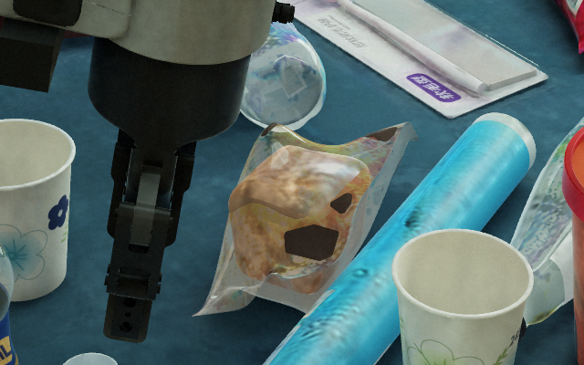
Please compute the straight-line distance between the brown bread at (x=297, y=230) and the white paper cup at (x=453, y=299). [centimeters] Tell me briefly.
The brown bread at (x=297, y=230) and the white paper cup at (x=453, y=299) are 9.5 cm apart.
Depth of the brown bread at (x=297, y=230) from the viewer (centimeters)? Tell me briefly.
The z-distance from the camera to the brown bread at (x=297, y=230) is 104.2 cm.
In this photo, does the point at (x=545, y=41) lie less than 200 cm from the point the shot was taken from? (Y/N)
Y
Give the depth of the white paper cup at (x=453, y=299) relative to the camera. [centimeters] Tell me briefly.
The distance between the lens and the white paper cup at (x=453, y=299) is 101.0 cm.
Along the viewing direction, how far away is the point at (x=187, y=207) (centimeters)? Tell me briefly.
The range from the camera to the point at (x=187, y=207) is 115.9 cm.
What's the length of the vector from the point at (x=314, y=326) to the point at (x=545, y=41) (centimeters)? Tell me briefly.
Taking depth into account, the point at (x=314, y=326) and the point at (x=545, y=41) are 41.1 cm apart.
